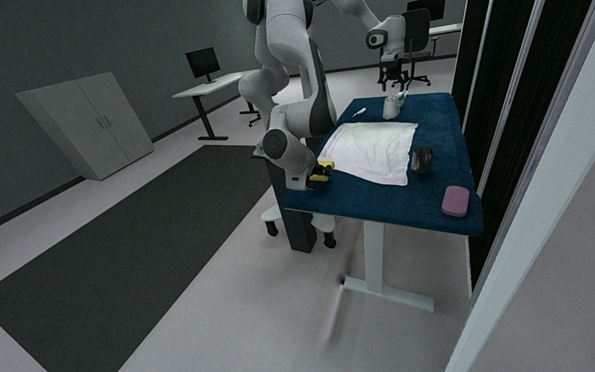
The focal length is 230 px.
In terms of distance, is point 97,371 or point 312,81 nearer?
point 312,81

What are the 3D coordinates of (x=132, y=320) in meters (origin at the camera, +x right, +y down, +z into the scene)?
(-0.970, 0.792, 1.375)

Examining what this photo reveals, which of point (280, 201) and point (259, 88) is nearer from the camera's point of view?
point (259, 88)

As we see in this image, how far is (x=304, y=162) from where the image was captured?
0.635 m

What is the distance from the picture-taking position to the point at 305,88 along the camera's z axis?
4.701 feet

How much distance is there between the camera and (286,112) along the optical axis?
0.589 metres

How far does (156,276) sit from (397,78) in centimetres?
194.8

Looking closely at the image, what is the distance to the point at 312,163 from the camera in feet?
2.198

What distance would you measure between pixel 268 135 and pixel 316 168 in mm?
219

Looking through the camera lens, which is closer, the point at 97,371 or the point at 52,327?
the point at 97,371

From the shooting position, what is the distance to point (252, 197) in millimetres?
2189

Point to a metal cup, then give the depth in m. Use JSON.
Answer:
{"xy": [422, 158], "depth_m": 0.804}

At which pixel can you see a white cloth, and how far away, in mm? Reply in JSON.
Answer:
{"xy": [383, 156], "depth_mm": 986}

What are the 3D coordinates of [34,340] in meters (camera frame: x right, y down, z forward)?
(-1.560, 0.919, 1.385)

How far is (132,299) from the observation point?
59.09 inches

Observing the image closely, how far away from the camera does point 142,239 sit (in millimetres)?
1989

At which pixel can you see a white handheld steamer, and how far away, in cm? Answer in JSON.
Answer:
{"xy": [390, 113], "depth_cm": 128.4}

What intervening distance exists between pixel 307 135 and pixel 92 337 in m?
1.721

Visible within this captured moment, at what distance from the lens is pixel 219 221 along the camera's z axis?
6.544 ft

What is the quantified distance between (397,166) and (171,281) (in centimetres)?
156.4
